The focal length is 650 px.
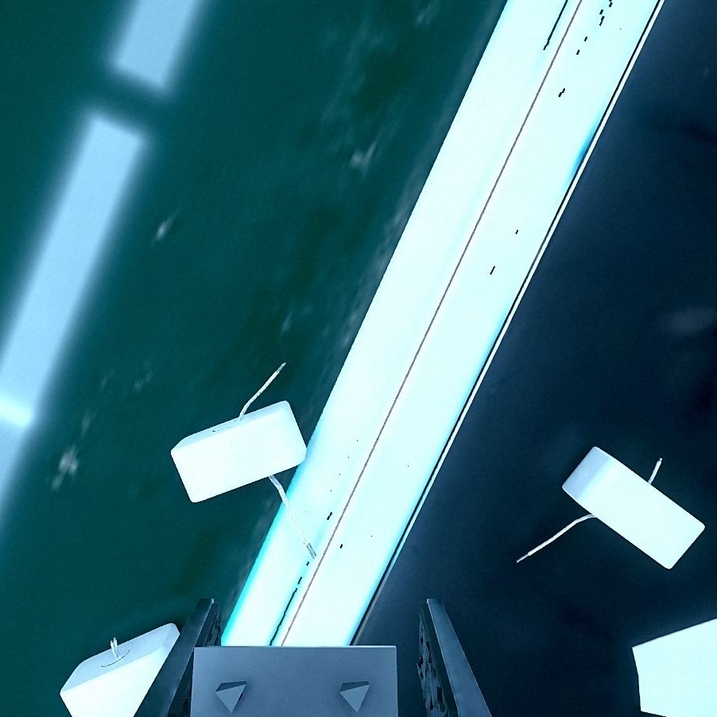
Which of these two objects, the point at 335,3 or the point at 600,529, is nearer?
the point at 335,3

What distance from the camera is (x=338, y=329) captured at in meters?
0.218

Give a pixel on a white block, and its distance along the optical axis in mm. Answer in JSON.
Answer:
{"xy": [249, 452], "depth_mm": 200}

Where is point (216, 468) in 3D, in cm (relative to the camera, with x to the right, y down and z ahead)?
(-4.4, 3.4, 20.1)

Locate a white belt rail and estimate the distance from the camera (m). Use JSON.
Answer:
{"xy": [440, 367], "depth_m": 0.218}

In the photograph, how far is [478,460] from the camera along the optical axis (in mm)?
224

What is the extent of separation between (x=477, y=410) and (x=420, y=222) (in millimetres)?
66

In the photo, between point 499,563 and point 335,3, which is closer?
point 335,3

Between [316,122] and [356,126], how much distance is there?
0.013 m

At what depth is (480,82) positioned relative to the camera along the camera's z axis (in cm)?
20.8

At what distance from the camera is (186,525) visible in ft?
0.736

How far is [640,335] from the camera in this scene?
221 millimetres

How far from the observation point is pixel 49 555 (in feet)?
0.736

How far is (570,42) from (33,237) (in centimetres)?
18.2

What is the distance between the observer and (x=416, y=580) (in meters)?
0.229

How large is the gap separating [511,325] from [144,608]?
16.1 cm

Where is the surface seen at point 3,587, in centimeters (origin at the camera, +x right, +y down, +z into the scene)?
(-12.5, 8.1, 22.5)

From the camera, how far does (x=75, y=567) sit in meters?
0.225
